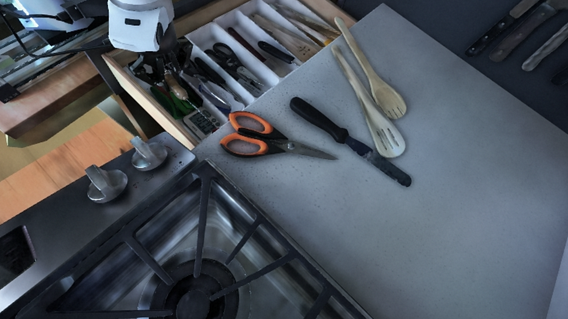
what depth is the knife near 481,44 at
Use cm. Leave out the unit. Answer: 58.9
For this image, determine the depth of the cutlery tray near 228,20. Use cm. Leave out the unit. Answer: 73.0
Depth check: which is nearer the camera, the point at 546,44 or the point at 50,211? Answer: point at 50,211
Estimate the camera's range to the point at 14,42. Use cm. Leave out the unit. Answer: 55.7
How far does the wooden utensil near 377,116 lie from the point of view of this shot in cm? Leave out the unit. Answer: 51.3
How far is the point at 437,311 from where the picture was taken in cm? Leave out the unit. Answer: 39.1
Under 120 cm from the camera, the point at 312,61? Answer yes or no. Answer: Yes.
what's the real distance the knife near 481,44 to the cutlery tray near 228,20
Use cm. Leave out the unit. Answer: 67.1
